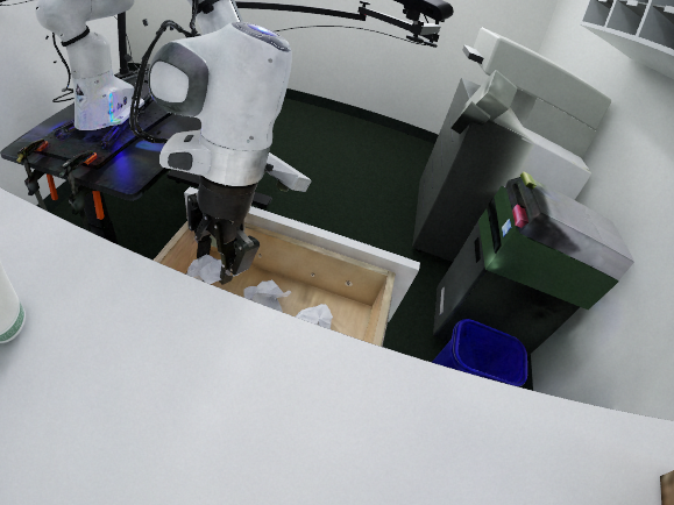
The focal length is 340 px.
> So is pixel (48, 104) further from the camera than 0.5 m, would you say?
yes
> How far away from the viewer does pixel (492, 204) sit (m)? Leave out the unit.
1.154
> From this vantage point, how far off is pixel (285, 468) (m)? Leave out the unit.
0.261
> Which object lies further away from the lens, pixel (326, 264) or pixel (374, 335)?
pixel (326, 264)
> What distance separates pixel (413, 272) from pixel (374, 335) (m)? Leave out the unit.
0.138
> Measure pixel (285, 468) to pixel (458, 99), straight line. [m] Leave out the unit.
1.854
